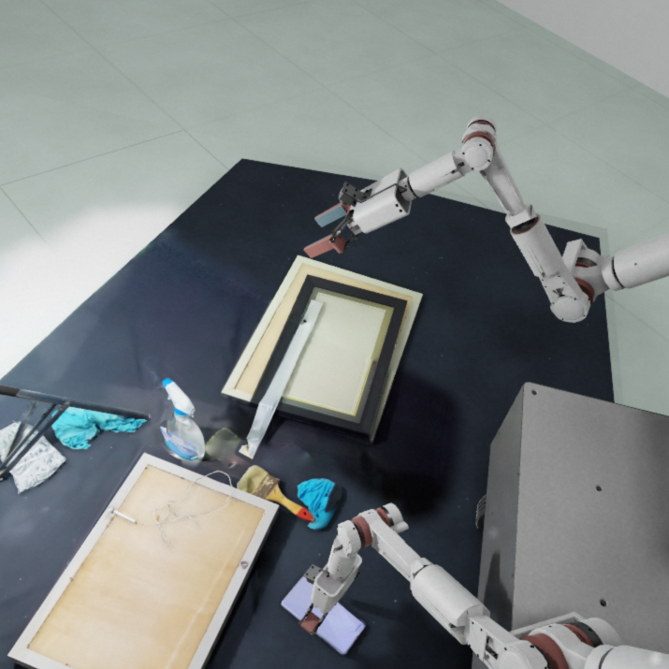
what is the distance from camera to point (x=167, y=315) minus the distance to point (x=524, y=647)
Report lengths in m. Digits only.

1.01

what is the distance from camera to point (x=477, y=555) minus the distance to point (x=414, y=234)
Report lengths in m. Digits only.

-0.68

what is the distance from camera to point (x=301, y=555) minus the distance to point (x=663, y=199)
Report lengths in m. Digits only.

-1.02

